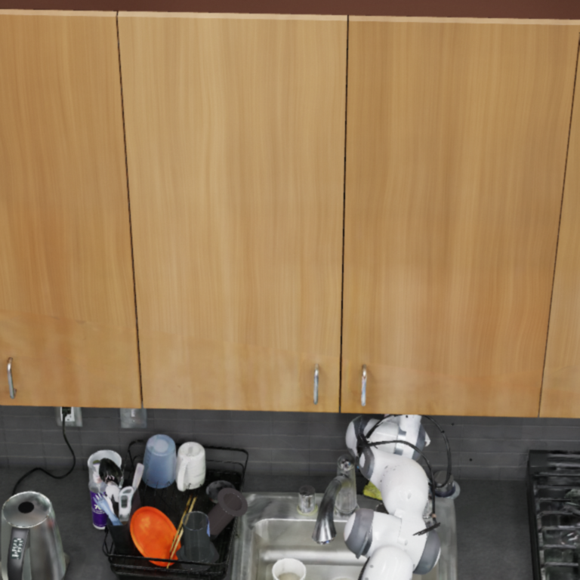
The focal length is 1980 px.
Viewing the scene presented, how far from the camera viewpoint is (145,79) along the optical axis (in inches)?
157.18

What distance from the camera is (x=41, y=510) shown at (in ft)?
15.40

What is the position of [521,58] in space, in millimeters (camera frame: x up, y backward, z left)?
(459, -3928, -459)

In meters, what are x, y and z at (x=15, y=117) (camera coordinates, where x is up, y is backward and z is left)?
(0.354, -4.062, 0.563)

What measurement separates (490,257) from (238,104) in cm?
66.0

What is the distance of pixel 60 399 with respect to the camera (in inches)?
179.84

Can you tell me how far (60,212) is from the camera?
166.01 inches

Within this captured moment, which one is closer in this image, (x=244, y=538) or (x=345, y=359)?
(x=345, y=359)

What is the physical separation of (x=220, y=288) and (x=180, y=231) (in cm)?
17.6

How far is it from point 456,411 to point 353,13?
1.07m

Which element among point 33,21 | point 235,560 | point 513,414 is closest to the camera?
point 33,21

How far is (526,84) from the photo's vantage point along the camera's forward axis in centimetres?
396.7

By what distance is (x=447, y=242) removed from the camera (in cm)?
423.2

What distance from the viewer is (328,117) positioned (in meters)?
4.04

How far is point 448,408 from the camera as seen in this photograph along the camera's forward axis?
454.3 centimetres

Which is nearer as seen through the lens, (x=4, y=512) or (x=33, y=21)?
(x=33, y=21)

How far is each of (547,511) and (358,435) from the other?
1.801ft

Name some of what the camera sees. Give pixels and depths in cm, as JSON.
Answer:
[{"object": "orange plate", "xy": [148, 523], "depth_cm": 484.5}, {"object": "black ladle", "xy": [114, 474], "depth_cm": 486.0}, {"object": "silver kettle", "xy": [27, 559], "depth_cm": 470.5}, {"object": "cabinet door", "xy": [418, 205], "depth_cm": 417.2}, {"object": "white peeler", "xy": [128, 491], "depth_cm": 480.2}, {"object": "black dish rack", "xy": [115, 556], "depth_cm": 474.0}]
